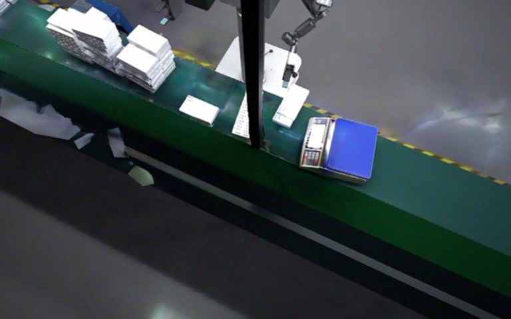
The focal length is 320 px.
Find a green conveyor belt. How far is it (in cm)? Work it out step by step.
Position in the image: (289, 174)
Edges: (250, 180), (263, 151)
Apparent size = sqrt((263 - 250)^2 + (180 - 151)^2) = 32 px
Real size ≈ 17.4 cm
Depth = focal length * real size / apparent size = 320 * 17.4 / 32 = 174.0 cm
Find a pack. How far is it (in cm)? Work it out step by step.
Position in the image: (289, 102)
Edges: (284, 97), (301, 106)
Apparent size = sqrt((301 - 284)^2 + (106 - 97)^2) = 19 px
Real size ≈ 10.8 cm
Depth = focal length * real size / apparent size = 320 * 10.8 / 19 = 181.9 cm
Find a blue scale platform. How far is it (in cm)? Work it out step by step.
Position in the image: (348, 152)
Edges: (331, 144), (374, 153)
Apparent size = sqrt((374 - 331)^2 + (153 - 144)^2) = 44 px
Real size ≈ 21.8 cm
Depth = focal length * real size / apparent size = 320 * 21.8 / 44 = 158.5 cm
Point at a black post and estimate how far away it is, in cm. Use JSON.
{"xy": [249, 42], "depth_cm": 94.9}
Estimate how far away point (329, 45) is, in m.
2.858
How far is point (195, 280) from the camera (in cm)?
216.4
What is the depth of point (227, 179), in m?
1.651
